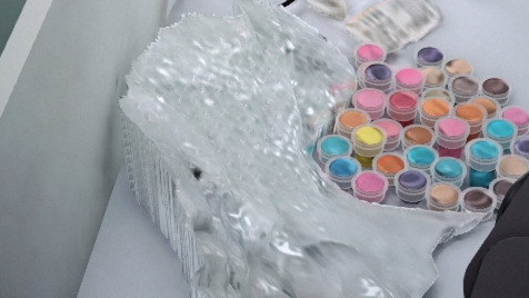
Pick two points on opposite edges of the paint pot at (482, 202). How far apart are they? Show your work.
Actual size ≈ 2.5 cm
Edges: (461, 194), (493, 209)
Size in pixels = sqrt((493 - 461)^2 + (209 - 194)^2) = 35 px
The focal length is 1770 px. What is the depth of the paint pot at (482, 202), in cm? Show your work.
Distance = focal length * actual size / size in pixels = 1770 * 2.5 / 35 = 126.4 cm
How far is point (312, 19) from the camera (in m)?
1.382
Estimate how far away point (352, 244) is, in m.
1.148
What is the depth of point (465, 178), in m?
1.236
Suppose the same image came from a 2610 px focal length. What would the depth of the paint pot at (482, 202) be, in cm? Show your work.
Distance = focal length * actual size / size in pixels = 2610 * 2.5 / 35 = 186.4 cm
